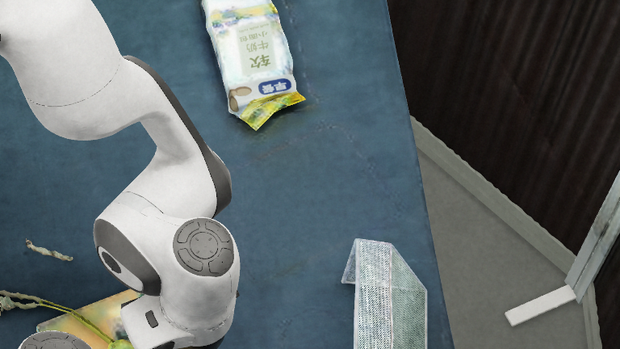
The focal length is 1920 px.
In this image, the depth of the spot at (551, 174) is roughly 10 ft.
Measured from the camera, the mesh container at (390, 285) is 8 ft away.
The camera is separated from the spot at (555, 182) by 10 ft.
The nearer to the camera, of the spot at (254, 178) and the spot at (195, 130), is the spot at (195, 130).
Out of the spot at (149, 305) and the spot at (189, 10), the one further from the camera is the spot at (189, 10).
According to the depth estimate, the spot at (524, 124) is 10 ft from the camera.
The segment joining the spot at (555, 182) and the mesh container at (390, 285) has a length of 3 ft.
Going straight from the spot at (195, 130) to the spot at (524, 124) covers 4 ft.
